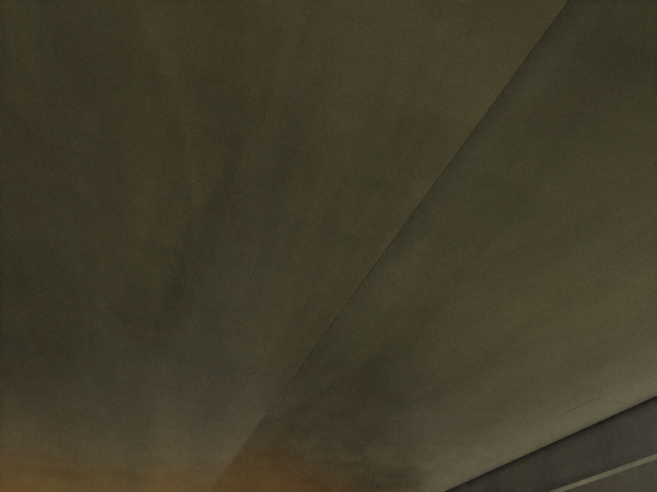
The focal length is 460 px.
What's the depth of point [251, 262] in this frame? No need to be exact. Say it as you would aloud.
thirty-five centimetres
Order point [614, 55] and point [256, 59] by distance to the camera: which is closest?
point [256, 59]
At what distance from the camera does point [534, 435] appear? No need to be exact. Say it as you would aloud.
seventy-eight centimetres
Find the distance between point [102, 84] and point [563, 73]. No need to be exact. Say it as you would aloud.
twenty-seven centimetres
